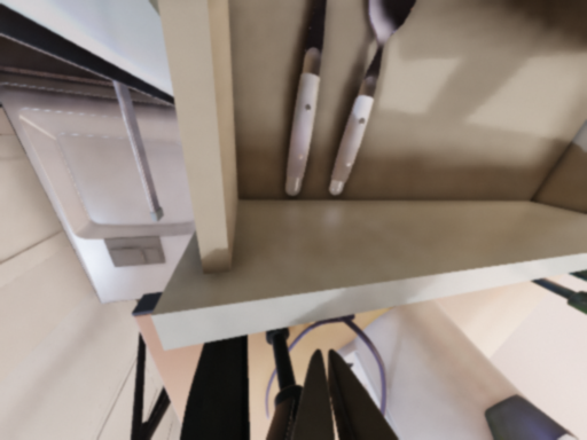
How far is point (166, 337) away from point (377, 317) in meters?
0.208

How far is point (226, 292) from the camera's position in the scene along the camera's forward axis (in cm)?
6.2

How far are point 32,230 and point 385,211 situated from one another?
895mm

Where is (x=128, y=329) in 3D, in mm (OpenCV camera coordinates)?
(-824, 548, 863)

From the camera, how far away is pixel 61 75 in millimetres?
386

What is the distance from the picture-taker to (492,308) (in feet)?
0.916

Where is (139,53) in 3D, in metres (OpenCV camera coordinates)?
(-0.088, -0.095, 0.099)

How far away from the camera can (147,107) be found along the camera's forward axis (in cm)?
44.2

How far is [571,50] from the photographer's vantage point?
0.170 meters

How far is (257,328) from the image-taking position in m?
0.067

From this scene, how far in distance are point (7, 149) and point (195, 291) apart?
31.96 inches

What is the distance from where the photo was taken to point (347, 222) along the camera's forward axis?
128 millimetres

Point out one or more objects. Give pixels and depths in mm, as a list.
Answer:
- spoon (391, 12): 120 mm

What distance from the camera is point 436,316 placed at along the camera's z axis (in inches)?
7.41

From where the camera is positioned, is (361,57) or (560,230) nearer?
(361,57)

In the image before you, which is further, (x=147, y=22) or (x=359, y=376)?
(x=359, y=376)

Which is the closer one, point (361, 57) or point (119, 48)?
point (119, 48)

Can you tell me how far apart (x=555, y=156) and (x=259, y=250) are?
409mm
